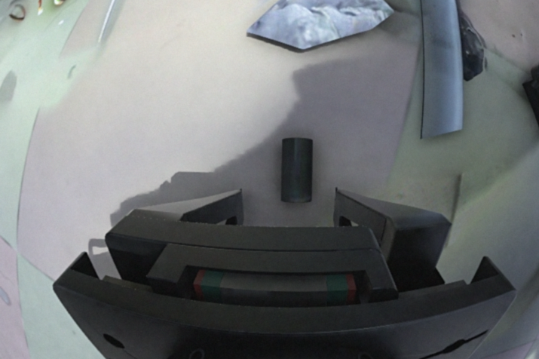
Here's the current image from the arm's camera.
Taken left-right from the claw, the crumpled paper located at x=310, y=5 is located 0.014 meters right.
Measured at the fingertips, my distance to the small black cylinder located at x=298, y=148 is 0.029 meters.
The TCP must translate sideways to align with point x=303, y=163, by 0.008 meters right.
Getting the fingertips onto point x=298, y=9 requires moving 0.006 meters right, 0.109 meters up and 0.045 meters forward.
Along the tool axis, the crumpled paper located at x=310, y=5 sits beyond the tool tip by 0.050 meters.
